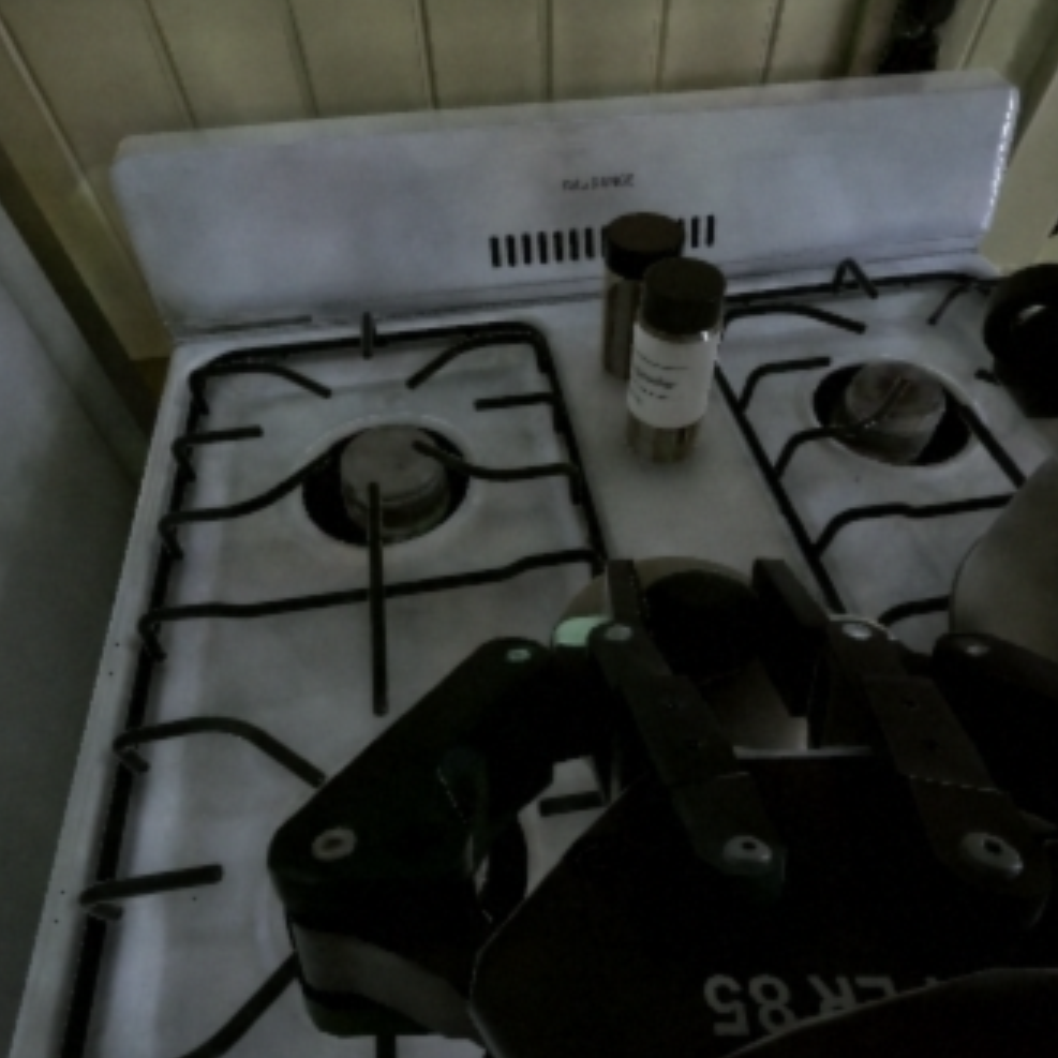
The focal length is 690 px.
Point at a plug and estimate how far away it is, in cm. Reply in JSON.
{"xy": [930, 11], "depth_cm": 48.1}
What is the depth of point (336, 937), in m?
0.079
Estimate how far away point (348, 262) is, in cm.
46.1
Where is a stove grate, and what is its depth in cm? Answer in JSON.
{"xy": [107, 889], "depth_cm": 24.1}
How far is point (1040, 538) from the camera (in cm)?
24.5
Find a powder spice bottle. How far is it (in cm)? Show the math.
Pixel: (673, 403)
Endpoints: (652, 465), (691, 257)
Size in pixels = sqrt((691 - 652)^2 + (465 - 257)^2) = 212 px
Real size ≈ 11.0 cm
Depth = focal length * real size / size in pixels = 690 * 11.0 / 212 = 35.8 cm
